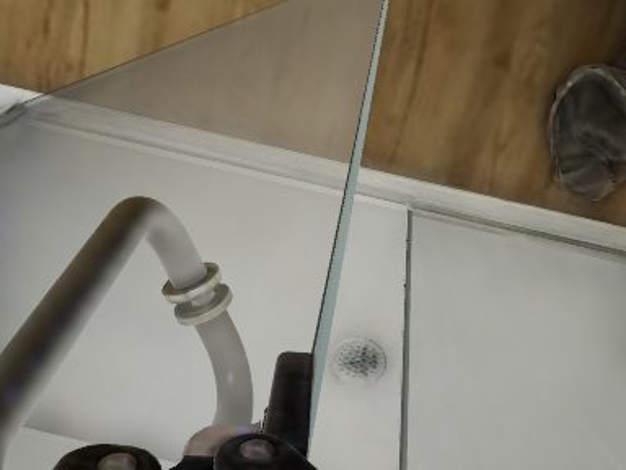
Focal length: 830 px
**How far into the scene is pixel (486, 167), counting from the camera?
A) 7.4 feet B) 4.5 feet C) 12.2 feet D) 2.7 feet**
B

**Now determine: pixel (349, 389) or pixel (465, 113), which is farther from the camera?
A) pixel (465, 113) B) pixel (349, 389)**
B

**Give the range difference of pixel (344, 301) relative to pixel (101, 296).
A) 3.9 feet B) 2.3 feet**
A

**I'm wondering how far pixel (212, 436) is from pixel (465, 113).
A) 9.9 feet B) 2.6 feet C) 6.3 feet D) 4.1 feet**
D

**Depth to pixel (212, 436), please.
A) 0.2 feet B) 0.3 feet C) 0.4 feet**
C

